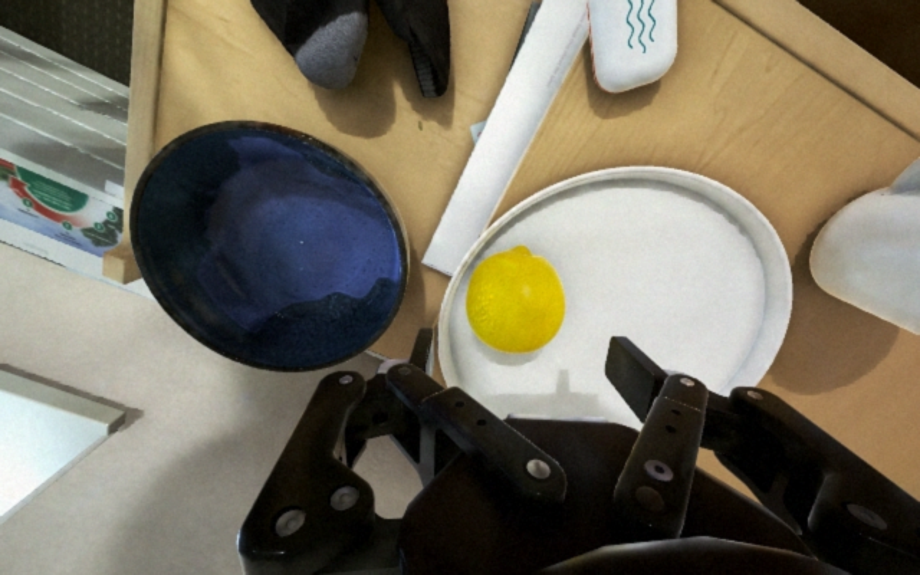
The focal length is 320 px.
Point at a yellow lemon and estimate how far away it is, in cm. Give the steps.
Position in the image: (503, 288)
Endpoints: (497, 253), (532, 351)
Size in pixels = √((532 − 497)² + (351 − 253)²) = 104 px
Real size ≈ 6.7 cm
Distance = focal length × real size / size in pixels = 320 × 6.7 / 104 = 20.6 cm
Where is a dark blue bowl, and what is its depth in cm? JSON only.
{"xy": [309, 217], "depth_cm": 26.8}
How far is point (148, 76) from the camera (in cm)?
23.7
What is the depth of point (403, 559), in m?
0.060
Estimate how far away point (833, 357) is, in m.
0.273
